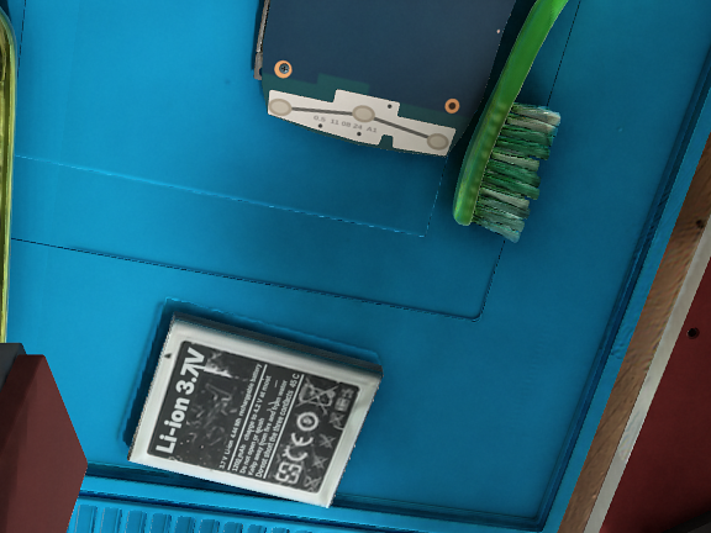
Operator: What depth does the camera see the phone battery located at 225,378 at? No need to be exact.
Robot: ~21 cm
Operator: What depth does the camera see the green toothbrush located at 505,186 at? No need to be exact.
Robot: ~19 cm
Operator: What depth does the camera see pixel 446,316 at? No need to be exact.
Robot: ~22 cm
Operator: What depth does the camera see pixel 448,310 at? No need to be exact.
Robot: ~22 cm
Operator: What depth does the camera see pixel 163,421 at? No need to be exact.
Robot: ~22 cm
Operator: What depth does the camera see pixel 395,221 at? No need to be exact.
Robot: ~21 cm
